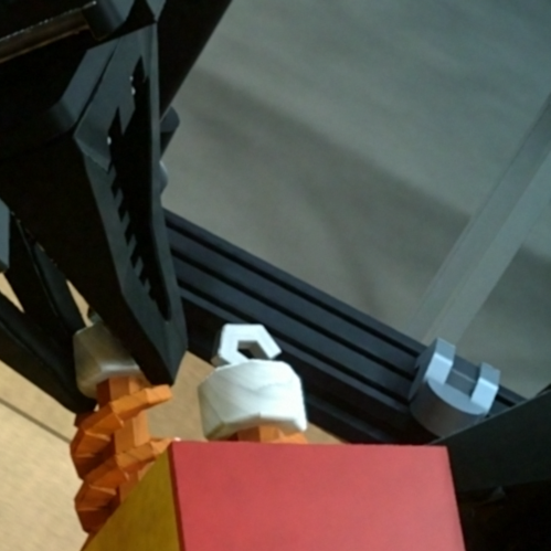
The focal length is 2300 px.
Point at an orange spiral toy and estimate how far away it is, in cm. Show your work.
Pixel: (235, 384)
Endpoints: (199, 384), (300, 384)
Apparent size = 300 - 199 = 101 px
Real size ≈ 1.9 cm
Depth = focal length · real size / apparent size = 2300 · 1.9 / 101 = 43.3 cm
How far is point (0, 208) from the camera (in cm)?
39.5
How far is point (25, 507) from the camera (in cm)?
64.3
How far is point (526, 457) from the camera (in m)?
0.445
